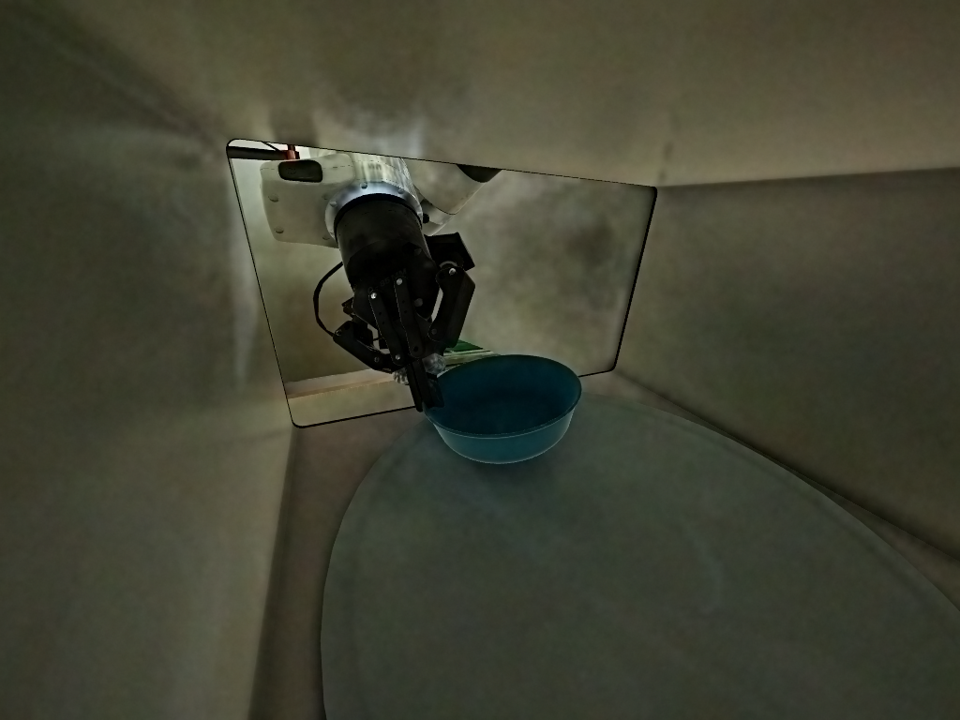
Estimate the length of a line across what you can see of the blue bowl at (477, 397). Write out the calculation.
Physical size ~ 11.0 cm
Opposite edges: (426, 416), (577, 402)
Size in pixels = sqrt((577 - 426)**2 + (416 - 402)**2) = 152 px
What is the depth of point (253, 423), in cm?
16.5
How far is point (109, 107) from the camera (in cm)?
8.4
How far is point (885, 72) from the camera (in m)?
0.075
